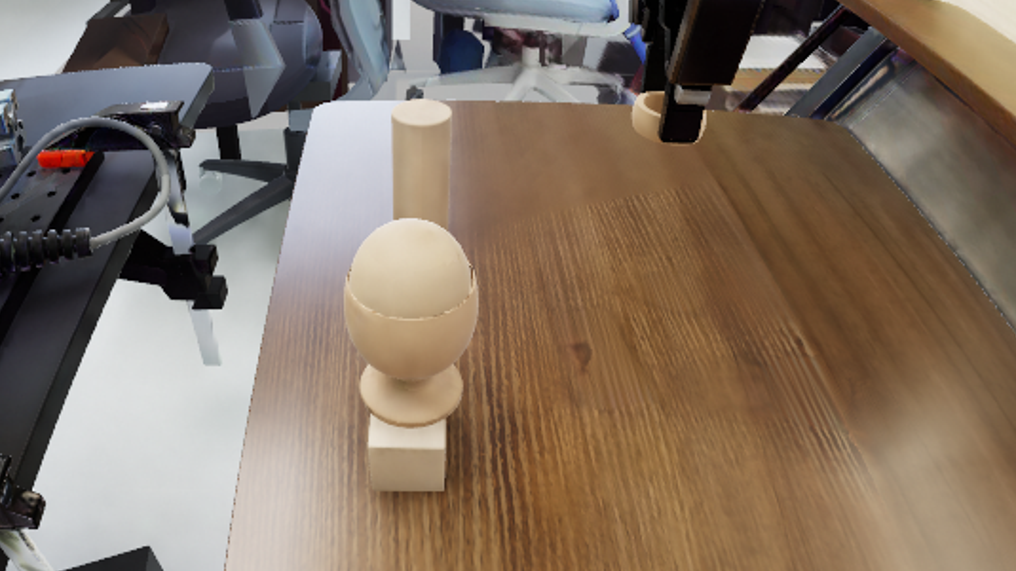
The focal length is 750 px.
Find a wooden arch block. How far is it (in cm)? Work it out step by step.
Location: (395, 452)
Opposite edges: (368, 452), (445, 452)
Span in the image = 445 - 368 = 77 px
Actual span ≈ 2.9 cm
Distance from the camera = focal length · actual span / span in the image = 750 · 2.9 / 77 = 28.2 cm
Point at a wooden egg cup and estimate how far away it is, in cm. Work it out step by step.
Location: (395, 361)
Opposite edges: (357, 349), (468, 343)
Span in the image = √((468 - 357)² + (349 - 343)²) = 111 px
Actual span ≈ 3.9 cm
Distance from the camera = focal length · actual span / span in the image = 750 · 3.9 / 111 = 26.4 cm
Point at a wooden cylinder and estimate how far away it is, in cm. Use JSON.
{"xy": [430, 150], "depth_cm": 35.1}
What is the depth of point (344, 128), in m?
0.53
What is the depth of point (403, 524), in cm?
28.4
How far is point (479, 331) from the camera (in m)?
0.37
